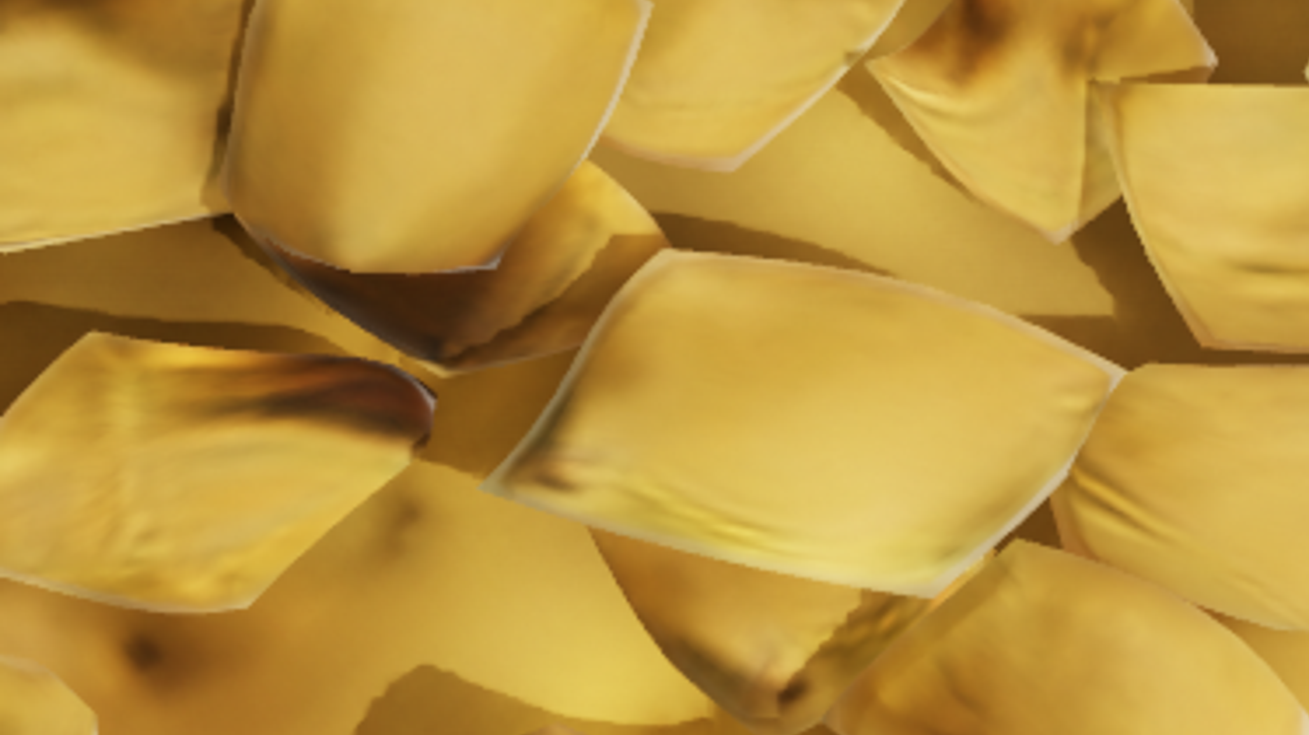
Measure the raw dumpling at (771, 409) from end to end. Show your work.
Physical span ≈ 3.4 cm
Opposite edges: (574, 360), (1060, 482)
Apparent span = √((1060 − 574)² + (482 − 360)²) = 501 px
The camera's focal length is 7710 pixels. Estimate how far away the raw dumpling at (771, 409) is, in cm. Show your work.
Depth = focal length × physical span ÷ apparent span = 7710 × 3.4 ÷ 501 = 52.3 cm
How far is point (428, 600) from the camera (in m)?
0.534
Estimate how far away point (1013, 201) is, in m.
0.538
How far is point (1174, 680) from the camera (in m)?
0.518
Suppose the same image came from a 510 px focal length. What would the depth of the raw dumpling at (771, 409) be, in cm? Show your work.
Depth = focal length × physical span ÷ apparent span = 510 × 3.4 ÷ 501 = 3.5 cm
